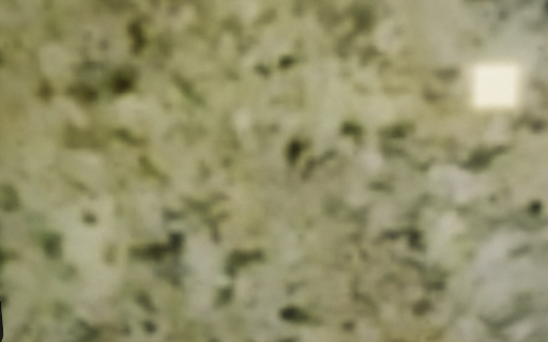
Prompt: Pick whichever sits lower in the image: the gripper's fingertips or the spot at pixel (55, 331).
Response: The spot at pixel (55, 331).

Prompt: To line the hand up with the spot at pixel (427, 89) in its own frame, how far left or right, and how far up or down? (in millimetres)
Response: Right: 35mm / up: 21mm.

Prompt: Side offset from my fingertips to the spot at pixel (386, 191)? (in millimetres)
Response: Right: 27mm.

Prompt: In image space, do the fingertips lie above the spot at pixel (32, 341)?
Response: Yes.

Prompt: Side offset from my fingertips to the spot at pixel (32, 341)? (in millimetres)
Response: Left: 61mm.

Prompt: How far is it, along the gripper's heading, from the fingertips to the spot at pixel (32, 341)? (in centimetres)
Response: Approx. 3.7cm.

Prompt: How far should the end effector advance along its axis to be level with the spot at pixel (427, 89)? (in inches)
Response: Approx. 1.6in.

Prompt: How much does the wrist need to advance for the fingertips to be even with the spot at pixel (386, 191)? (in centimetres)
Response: Approx. 3.9cm.

